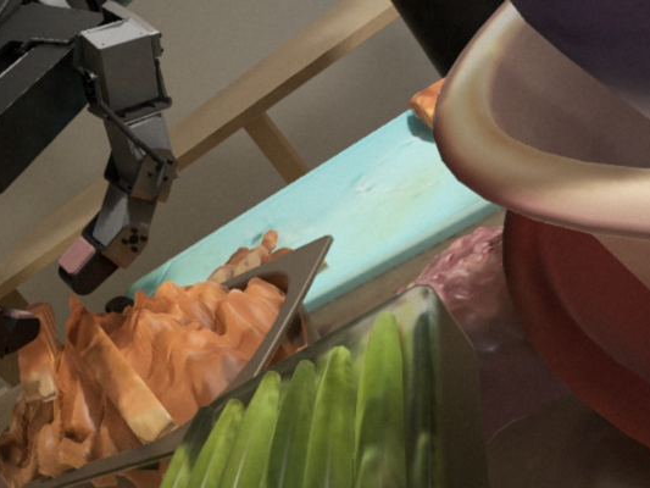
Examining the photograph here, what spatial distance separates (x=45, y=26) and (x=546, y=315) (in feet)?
1.124

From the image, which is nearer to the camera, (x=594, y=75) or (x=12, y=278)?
(x=594, y=75)

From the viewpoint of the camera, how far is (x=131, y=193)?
43.7 centimetres

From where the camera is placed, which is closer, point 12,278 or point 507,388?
point 507,388

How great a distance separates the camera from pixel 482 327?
341mm

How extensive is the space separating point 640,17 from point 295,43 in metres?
2.042

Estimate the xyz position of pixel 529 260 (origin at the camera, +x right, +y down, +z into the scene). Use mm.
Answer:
(65, 5, 244)

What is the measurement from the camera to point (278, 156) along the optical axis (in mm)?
2396

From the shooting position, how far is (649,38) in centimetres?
16.0

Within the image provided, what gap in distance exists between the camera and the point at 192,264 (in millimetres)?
880

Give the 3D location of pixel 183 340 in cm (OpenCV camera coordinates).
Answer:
(-8.7, 6.0, 47.3)

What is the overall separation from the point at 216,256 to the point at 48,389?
0.373 meters

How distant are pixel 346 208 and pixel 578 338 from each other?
1.662ft

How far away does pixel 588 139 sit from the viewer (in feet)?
0.868

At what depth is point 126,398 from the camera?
427 mm

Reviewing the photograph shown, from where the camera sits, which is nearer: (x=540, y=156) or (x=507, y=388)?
(x=540, y=156)

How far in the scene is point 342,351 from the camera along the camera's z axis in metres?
0.298
